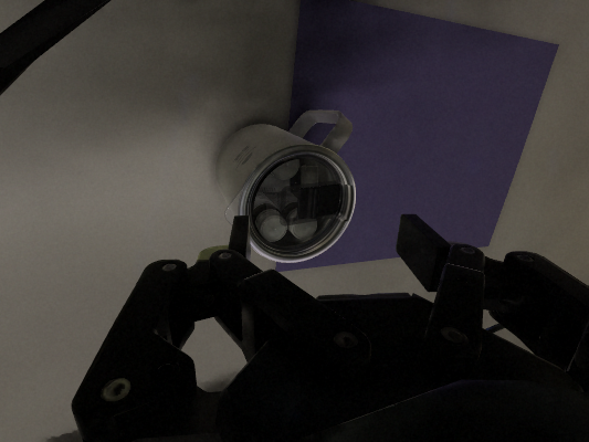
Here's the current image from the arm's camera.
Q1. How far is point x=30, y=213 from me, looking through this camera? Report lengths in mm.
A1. 255

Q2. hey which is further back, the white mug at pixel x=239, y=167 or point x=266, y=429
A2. white mug at pixel x=239, y=167

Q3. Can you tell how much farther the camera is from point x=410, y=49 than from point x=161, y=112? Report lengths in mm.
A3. 60

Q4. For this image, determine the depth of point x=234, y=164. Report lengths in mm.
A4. 241

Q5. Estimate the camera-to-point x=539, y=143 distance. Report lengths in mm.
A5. 454

